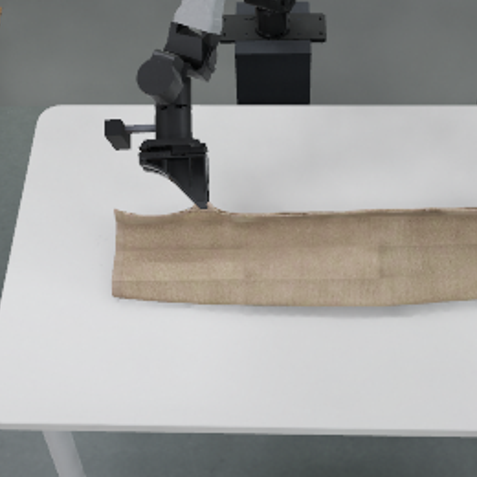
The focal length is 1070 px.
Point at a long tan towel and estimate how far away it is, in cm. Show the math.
Position in the image: (303, 268)
Edge pixels: (383, 209), (387, 306)
Span in pixels = √((387 − 383)² + (306 − 209)²) = 97 px
True span ≈ 14.4 cm
Distance = focal length × true span ÷ span in pixels = 1070 × 14.4 ÷ 97 = 158.8 cm
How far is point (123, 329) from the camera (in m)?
1.593
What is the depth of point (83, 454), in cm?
229.8
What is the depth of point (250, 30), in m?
2.010
